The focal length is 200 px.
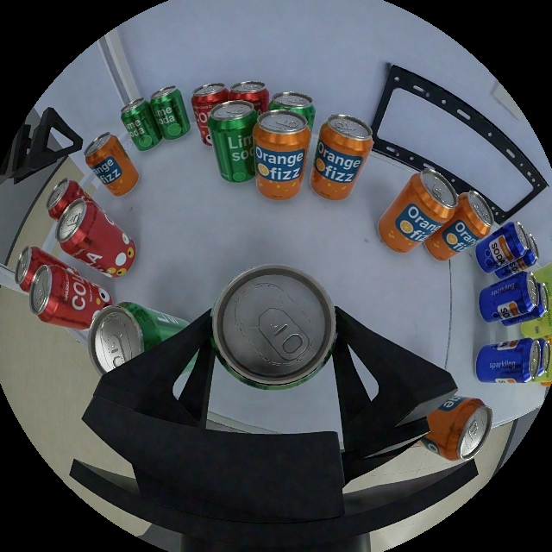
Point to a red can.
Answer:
(72, 300)

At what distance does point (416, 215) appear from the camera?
17.8cm

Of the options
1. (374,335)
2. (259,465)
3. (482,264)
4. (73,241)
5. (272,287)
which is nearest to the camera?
(259,465)

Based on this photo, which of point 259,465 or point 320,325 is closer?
point 259,465

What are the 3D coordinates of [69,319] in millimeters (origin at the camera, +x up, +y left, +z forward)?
(-47, 225, 136)

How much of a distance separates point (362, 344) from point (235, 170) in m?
0.263

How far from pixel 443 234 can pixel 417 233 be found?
67mm

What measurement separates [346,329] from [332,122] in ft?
0.742

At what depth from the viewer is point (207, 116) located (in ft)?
0.800

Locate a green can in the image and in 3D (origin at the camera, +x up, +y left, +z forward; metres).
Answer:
[255, 320], at (-0.020, 0.009, 0.088)

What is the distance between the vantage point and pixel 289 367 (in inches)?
3.24

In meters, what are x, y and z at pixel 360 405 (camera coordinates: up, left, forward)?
(-0.064, -0.042, 0.080)

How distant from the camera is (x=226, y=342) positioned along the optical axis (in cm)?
8.5

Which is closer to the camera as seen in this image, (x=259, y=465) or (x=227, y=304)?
(x=259, y=465)

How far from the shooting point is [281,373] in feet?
0.268

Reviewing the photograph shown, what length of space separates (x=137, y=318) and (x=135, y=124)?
1.276ft

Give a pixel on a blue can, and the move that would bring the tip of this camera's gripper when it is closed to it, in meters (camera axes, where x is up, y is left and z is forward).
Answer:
(492, 356), offset (-0.098, -0.326, 0.048)

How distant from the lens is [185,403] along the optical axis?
8.2 centimetres

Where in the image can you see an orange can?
(107,169)

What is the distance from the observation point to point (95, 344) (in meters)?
0.101

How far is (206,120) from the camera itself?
0.252 m
